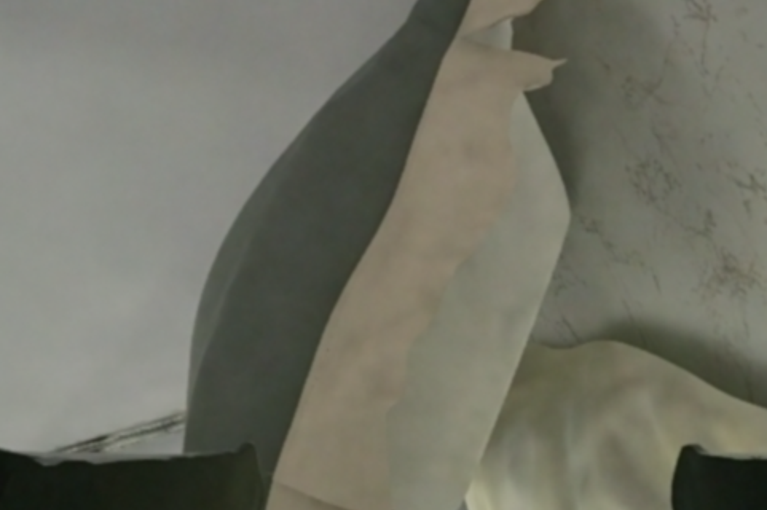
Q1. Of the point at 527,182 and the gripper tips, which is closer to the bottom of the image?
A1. the gripper tips

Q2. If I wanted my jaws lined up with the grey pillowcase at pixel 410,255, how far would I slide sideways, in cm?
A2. left by 1.7 cm

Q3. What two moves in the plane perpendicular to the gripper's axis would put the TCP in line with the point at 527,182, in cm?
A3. right by 3.3 cm, down by 2.4 cm

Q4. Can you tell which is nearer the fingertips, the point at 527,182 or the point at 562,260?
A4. the point at 527,182

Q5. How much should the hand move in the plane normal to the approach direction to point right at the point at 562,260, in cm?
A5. right by 7.1 cm, down by 11.2 cm

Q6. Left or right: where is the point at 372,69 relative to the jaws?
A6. left

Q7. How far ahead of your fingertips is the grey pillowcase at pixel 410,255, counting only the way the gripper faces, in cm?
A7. 9.8 cm

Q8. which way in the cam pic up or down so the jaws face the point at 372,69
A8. up

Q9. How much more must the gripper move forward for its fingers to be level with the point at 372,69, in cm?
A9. 19.4 cm

